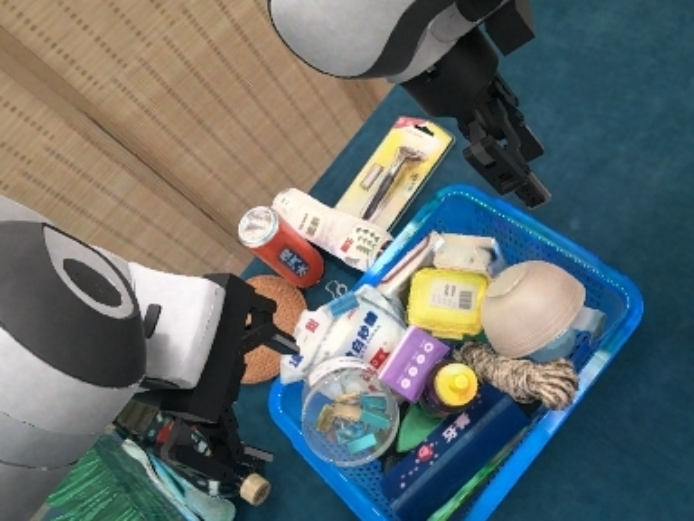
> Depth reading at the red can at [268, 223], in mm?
766
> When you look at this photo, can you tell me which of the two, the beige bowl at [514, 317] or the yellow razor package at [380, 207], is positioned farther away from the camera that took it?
yellow razor package
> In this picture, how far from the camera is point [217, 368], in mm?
391
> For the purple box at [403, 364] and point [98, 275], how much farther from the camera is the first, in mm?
325
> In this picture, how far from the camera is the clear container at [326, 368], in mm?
674
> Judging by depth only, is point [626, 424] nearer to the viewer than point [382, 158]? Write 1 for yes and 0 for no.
1
